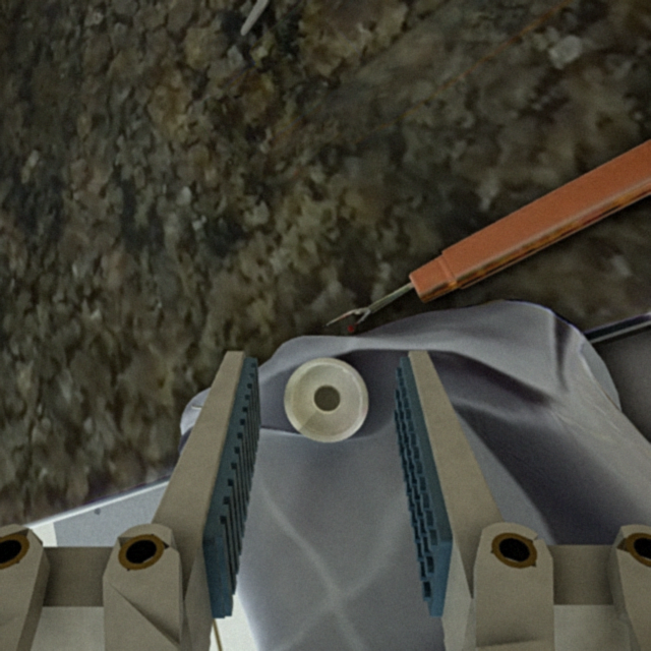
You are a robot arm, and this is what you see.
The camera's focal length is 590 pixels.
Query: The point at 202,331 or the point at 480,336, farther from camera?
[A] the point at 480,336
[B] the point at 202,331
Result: B
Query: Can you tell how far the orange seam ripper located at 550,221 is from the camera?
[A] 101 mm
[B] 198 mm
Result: B
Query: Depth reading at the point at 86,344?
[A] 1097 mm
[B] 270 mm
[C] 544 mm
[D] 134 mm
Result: B
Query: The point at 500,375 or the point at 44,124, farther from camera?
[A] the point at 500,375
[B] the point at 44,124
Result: B
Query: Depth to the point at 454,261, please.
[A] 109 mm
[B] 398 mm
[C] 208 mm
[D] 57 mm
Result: C
